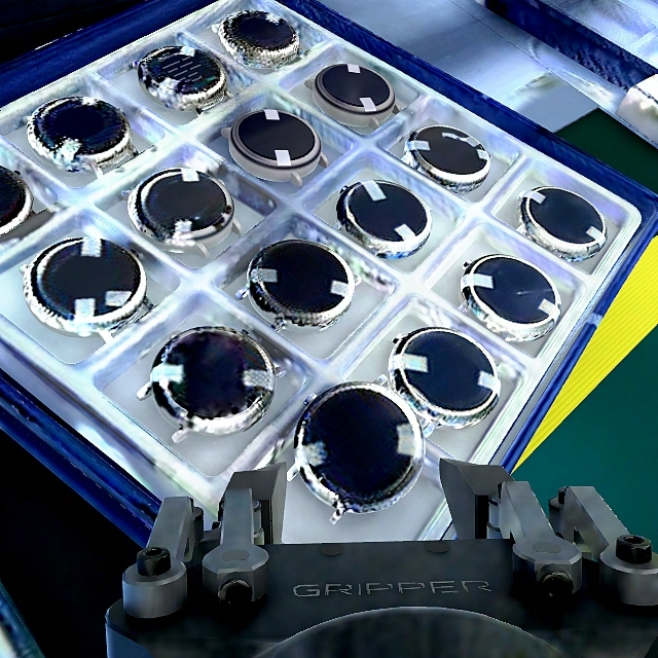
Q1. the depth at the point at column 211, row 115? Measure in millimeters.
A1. Approximately 342mm

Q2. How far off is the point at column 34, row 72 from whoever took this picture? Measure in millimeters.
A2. Approximately 342mm

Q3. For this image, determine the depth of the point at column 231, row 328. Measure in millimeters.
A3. Approximately 267mm

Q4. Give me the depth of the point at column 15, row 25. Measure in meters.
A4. Approximately 0.422m

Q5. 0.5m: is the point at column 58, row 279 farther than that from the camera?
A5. No

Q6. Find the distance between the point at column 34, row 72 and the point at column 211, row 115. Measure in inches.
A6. Approximately 3.5in

